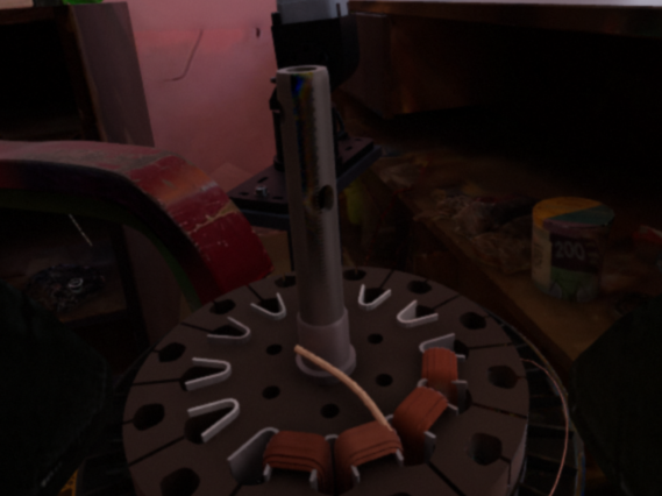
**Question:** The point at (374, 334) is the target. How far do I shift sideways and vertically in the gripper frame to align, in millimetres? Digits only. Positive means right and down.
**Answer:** (13, 39)

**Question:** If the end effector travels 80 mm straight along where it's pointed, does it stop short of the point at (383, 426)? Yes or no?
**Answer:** No.

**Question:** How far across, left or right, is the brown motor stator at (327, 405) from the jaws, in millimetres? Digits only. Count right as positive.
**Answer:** -3

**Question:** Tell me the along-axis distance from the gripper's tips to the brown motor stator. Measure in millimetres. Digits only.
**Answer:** 53

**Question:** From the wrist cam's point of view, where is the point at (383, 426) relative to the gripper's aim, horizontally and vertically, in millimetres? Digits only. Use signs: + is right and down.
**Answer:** (13, 42)

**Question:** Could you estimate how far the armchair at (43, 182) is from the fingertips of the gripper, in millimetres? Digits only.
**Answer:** 315

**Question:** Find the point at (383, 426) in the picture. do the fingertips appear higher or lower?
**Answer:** Higher.

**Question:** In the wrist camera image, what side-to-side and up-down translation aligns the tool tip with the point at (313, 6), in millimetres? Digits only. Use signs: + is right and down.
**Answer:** (-23, -119)

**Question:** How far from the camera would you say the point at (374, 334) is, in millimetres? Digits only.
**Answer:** 187

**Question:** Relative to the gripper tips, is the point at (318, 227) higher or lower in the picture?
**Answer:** Higher.

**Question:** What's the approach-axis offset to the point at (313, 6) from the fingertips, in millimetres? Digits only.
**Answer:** 363

